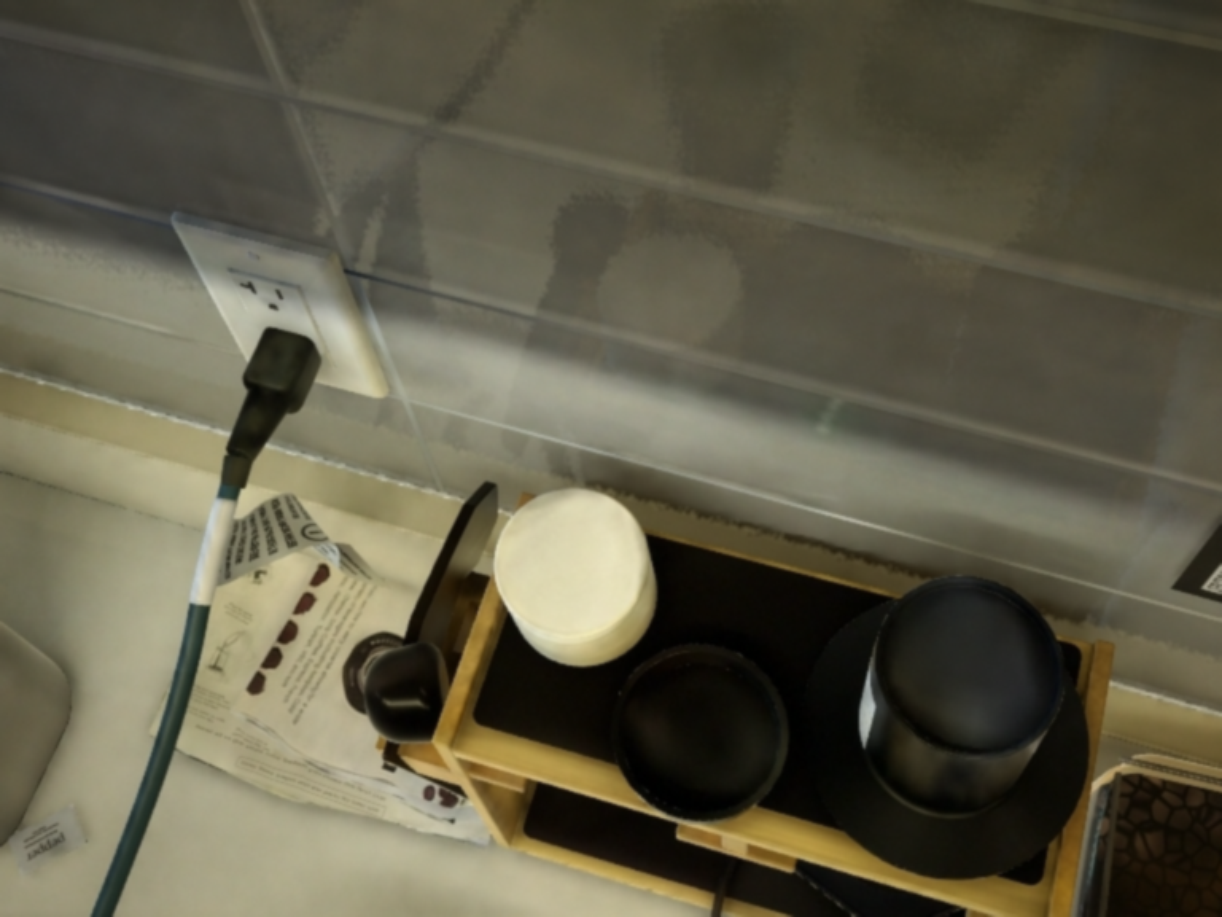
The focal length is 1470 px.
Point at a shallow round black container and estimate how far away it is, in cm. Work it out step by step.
Pixel: (707, 753)
Opposite edges: (636, 669), (763, 796)
Size in the image = √((763 - 636)² + (796 - 669)²) = 180 px
Actual size ≈ 7.1 cm
Distance from the camera = focal length · actual size / size in the image = 1470 · 7.1 / 180 = 58.0 cm
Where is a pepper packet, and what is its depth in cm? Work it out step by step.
Pixel: (67, 830)
Opposite edges: (14, 858), (80, 822)
Size in the image = √((80 - 14)² + (858 - 822)²) = 75 px
Actual size ≈ 3.8 cm
Distance from the camera = focal length · actual size / size in the image = 1470 · 3.8 / 75 = 74.5 cm
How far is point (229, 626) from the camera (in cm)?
82.9
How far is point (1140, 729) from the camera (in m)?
0.679
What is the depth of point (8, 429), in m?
0.812
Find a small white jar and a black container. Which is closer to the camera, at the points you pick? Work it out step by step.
Small white jar: pixel (559, 562), depth ≈ 58.2 cm
Black container: pixel (923, 694), depth ≈ 51.1 cm
Depths: 51.1 < 58.2
Closer: black container
